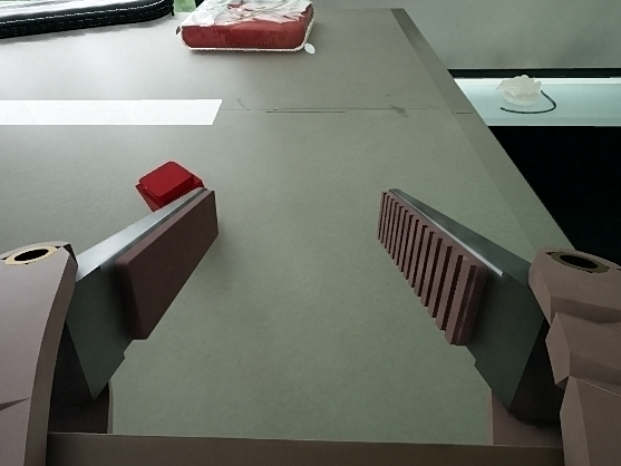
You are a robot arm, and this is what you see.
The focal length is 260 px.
Input: What is the depth value of the red packet near (204,22)?
Output: 36.5 centimetres
Input: Next: the surface at (591,234) or the crumpled tissue near (523,87), which is closer to the camera?
Output: The crumpled tissue near (523,87)
Input: How far away does the surface at (595,166) sit from the point where this was shot?
Output: 100.8 centimetres
Input: is the surface at (58,210) further away than 12 centimetres from cam
Return a boolean.
Output: True
Input: please estimate depth for the surface at (116,398)
Output: 13.5 centimetres
Input: how far the red packet near (204,22) from the crumpled tissue near (523,87)
Output: 93.9 centimetres
